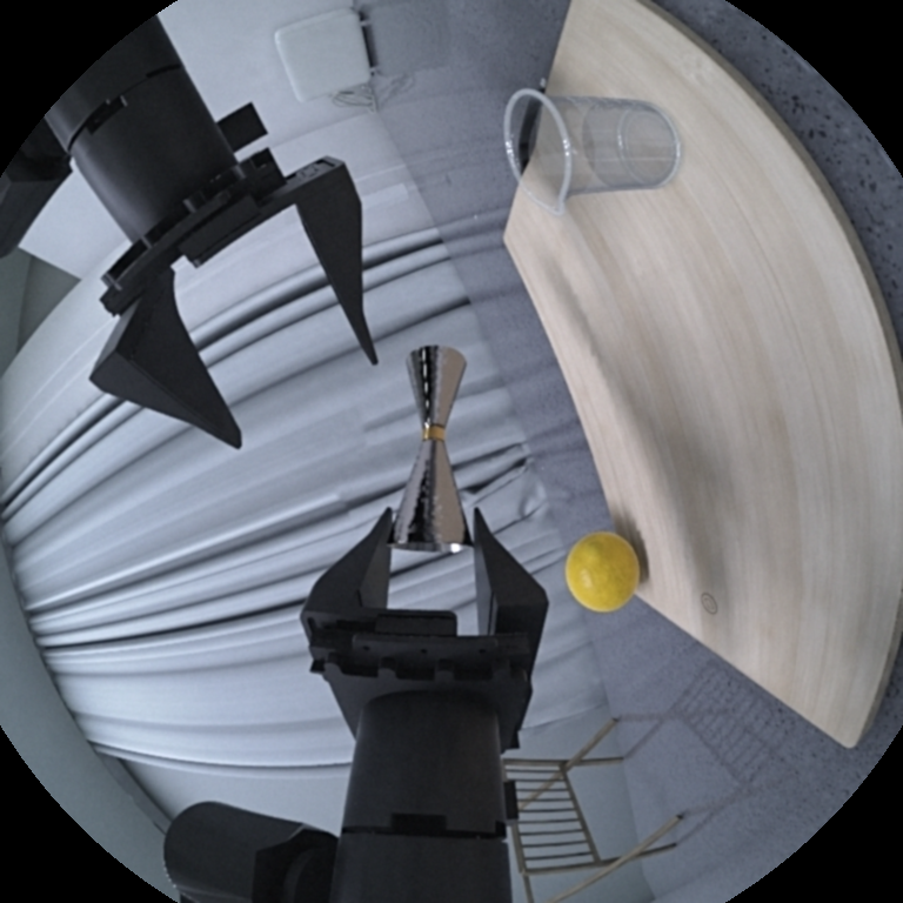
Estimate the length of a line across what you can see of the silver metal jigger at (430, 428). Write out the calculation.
Actual size ≈ 12.1 cm
Opposite edges: (430, 345), (430, 552)
Size in pixels = 552 - 345 = 207 px
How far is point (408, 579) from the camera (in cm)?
64.7
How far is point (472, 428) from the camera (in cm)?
66.4
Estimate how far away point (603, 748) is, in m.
0.735
